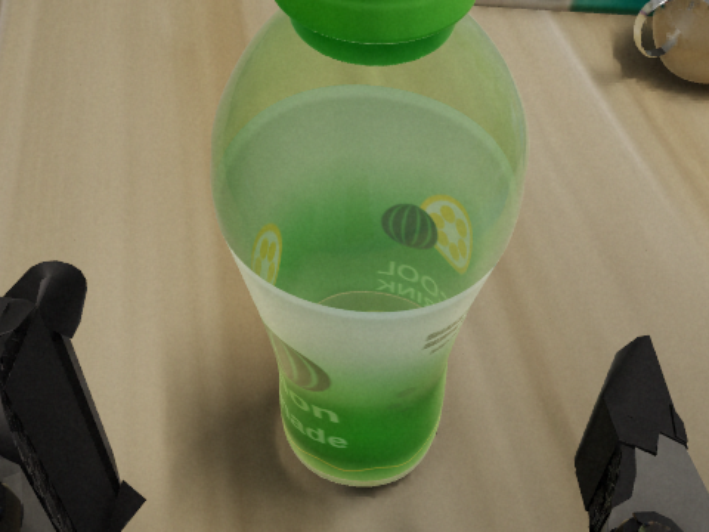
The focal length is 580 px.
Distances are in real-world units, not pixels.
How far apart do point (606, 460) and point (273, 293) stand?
0.068 meters

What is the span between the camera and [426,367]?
0.146m

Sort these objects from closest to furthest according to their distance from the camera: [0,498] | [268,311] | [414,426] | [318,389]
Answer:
[0,498] → [268,311] → [318,389] → [414,426]

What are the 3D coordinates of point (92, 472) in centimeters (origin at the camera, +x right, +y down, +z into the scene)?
(-4.9, 3.9, 11.1)

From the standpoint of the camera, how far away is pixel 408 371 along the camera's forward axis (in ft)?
0.469

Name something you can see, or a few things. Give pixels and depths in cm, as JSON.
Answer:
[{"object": "green plastic drink bottle", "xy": [352, 207], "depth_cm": 9.2}]

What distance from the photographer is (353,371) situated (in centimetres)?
14.0

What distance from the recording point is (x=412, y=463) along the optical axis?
21.9 centimetres

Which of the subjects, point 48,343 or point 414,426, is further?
point 414,426

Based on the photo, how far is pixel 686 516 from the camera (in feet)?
0.284

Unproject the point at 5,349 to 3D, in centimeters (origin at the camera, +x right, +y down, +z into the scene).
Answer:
(-5.0, 1.2, 8.6)

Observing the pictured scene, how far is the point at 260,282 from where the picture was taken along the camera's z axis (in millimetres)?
114

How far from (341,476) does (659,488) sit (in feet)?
0.474

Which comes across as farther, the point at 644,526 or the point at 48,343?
the point at 48,343

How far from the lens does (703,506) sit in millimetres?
88

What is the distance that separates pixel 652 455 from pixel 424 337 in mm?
49

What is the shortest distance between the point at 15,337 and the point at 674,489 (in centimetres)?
10.4

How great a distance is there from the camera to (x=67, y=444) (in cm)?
10.1
